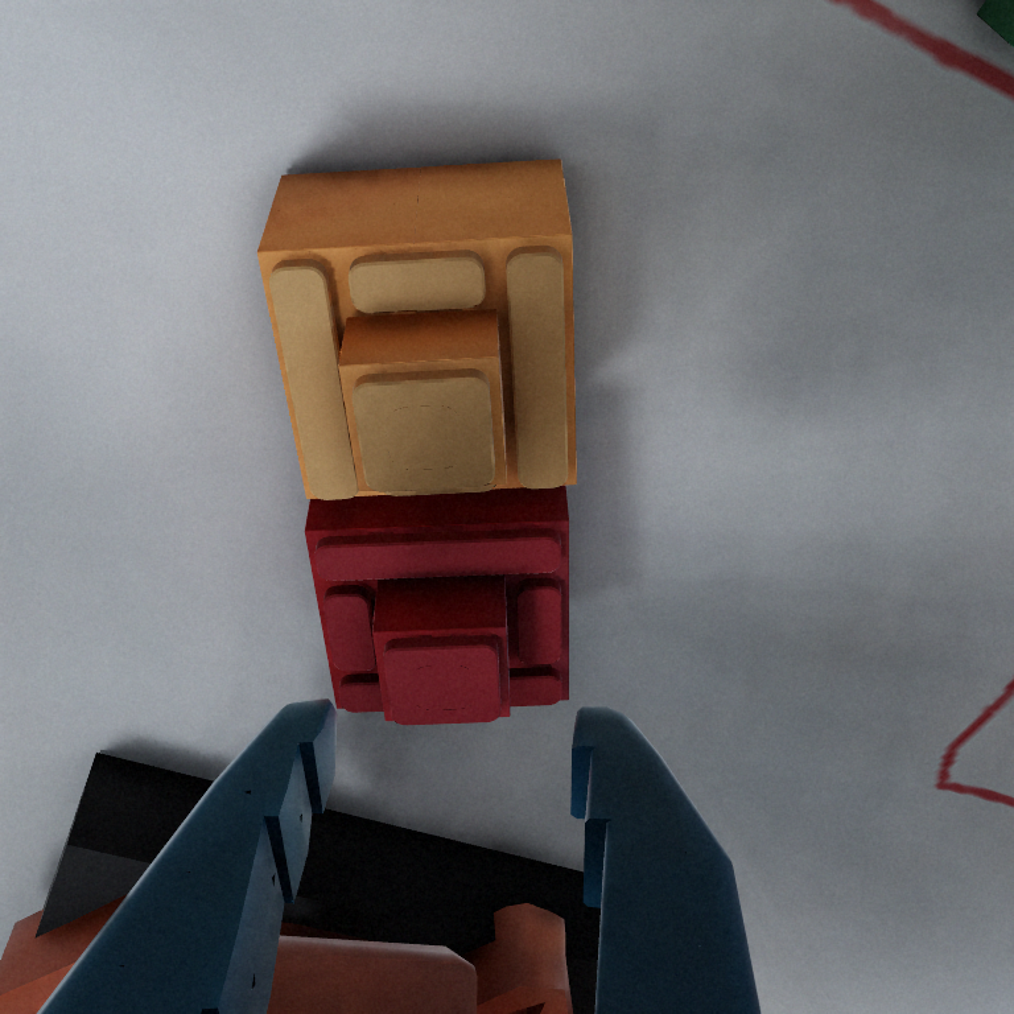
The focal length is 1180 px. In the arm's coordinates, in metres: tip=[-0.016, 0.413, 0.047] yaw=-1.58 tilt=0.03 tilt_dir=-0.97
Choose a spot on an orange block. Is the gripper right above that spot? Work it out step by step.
Orange block: pixel (475, 330)
Spot straight below the gripper: (465, 570)
Gap right in the image ≈ 0.002 m
Gap up in the image ≈ 0.036 m
Image right, in the arm's axes = (cos(yaw), sin(yaw)) = (cos(-1.58), sin(-1.58)) = (-0.009, -1.000)
Image up, in the arm's axes = (-sin(yaw), cos(yaw)) = (1.000, -0.009)
Move = gap right * image right + gap up * image up = 0.002 * (-0.009, -1.000) + 0.036 * (1.000, -0.009) = (0.036, -0.002) m
Target = tip + move = (-0.016, 0.413) + (0.036, -0.002) = (0.020, 0.411) m
Distance to move = sqrt(0.036^2 + (-0.002)^2) = 0.036 m
Lined up (within 0.02 m)? 0.036 >= 0.02, so no
